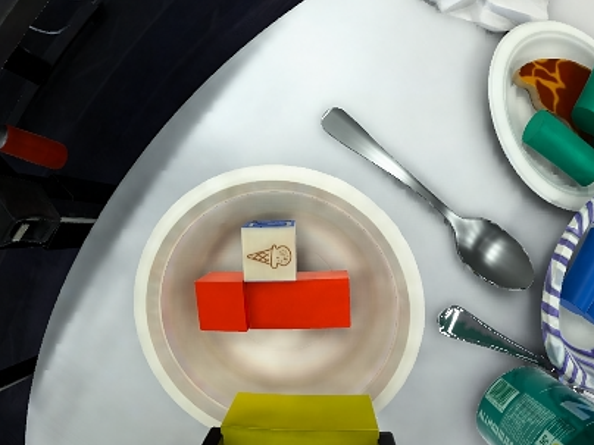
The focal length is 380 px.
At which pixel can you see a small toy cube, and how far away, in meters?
[280,254], 0.205 meters

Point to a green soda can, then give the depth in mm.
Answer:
[557,435], 140 mm

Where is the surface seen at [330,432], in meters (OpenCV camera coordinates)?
(0.011, 0.078, 0.125)

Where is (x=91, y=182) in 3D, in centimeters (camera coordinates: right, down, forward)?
(-27.0, -5.0, 44.3)

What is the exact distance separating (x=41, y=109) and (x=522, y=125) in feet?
4.533

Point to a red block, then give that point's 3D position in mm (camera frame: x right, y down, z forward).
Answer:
(308, 306), at (6, 47, 208)

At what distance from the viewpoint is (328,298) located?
0.207m

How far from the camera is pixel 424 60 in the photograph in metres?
0.239

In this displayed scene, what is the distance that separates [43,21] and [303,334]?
153.6 cm

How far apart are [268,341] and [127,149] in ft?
3.210

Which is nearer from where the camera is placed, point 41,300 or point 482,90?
point 482,90

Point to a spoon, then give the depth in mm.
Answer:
(472, 243), 234 mm

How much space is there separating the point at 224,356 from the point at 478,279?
0.179 m

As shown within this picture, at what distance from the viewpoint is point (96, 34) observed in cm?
104.9

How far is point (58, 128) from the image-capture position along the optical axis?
3.466 feet

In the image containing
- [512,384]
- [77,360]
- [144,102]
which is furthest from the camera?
[144,102]

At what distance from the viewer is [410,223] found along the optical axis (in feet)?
0.787

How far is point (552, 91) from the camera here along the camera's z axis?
0.215 meters

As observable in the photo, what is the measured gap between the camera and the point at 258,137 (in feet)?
0.812

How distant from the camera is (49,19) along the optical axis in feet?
3.505
